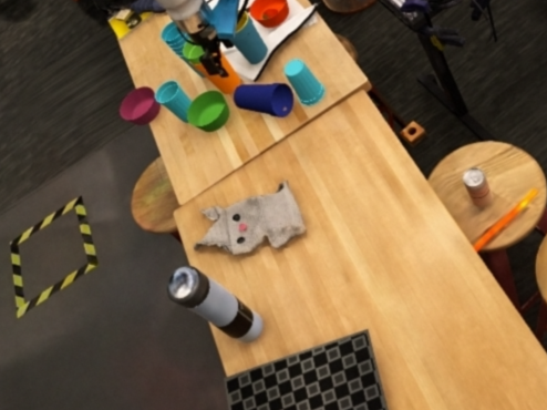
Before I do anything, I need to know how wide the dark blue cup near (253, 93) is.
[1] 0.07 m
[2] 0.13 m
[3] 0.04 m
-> [1] 0.07 m
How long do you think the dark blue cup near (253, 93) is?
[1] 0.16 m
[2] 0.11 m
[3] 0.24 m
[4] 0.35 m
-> [1] 0.16 m
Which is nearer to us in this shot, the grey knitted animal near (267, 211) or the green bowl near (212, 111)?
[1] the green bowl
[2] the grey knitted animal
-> [2] the grey knitted animal
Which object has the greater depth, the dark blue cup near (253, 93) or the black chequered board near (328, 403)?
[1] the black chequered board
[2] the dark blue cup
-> [2] the dark blue cup
